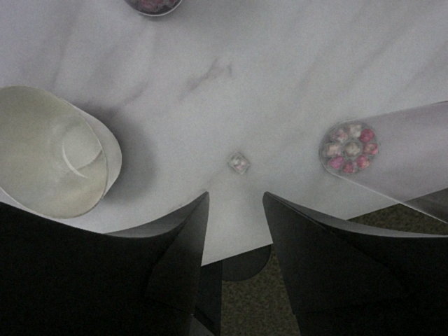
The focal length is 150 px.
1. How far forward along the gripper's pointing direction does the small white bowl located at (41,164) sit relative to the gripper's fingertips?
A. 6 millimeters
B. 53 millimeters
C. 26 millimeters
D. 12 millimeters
B
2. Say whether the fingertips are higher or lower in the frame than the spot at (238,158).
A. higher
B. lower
B
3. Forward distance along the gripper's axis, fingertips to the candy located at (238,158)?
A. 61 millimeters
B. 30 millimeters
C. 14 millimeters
A
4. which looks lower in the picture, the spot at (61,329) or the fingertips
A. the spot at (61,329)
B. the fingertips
A
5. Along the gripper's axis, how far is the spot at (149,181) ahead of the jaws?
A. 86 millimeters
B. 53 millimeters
B
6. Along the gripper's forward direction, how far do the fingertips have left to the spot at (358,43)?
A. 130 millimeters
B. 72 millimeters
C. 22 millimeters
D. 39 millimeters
A
